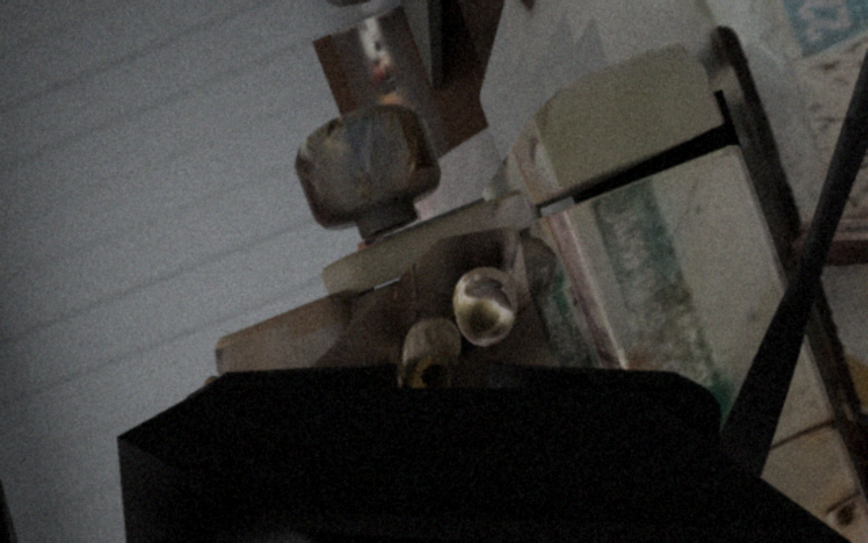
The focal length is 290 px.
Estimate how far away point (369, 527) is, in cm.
2.2
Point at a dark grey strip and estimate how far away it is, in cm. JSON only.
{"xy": [765, 397], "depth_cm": 9.7}
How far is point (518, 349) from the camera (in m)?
0.175
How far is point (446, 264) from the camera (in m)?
0.150
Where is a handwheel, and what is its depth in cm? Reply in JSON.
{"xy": [356, 181], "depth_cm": 16.5}
